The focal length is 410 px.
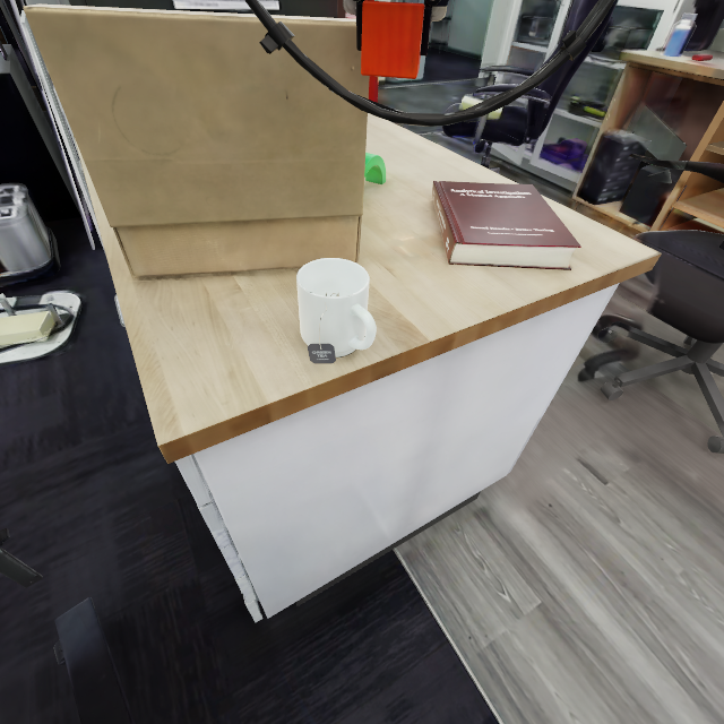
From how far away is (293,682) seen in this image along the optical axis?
953 mm

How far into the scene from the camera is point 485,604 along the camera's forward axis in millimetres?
1087

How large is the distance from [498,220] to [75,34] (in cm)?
57.9

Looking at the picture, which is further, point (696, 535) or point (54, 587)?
point (696, 535)

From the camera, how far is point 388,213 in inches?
29.95

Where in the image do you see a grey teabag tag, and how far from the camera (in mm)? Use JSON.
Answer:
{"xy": [325, 352], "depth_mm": 428}

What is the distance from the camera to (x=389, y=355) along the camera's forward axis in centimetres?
48.6

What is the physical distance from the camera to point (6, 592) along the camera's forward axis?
1.060 metres

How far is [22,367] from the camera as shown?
1618 millimetres

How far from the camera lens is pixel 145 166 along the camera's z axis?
1.531ft

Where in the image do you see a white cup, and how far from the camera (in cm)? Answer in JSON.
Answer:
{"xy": [350, 313], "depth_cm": 43.1}

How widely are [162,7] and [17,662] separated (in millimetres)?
1568

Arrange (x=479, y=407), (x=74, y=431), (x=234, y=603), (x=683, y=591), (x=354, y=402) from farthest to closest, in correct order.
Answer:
1. (x=74, y=431)
2. (x=683, y=591)
3. (x=234, y=603)
4. (x=479, y=407)
5. (x=354, y=402)

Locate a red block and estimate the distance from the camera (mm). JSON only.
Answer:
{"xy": [402, 42], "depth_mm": 355}

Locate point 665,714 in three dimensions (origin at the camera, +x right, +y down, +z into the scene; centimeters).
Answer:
(70.1, 81.4, 94.2)

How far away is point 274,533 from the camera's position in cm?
68.4

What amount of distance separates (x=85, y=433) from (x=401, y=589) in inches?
45.91

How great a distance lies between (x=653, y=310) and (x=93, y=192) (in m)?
1.543

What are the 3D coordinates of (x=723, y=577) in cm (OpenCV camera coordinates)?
(103.1, 61.5, 116.3)

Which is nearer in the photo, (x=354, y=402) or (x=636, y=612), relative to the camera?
(x=354, y=402)

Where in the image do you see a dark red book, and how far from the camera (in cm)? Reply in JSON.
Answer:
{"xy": [503, 222], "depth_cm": 67.1}
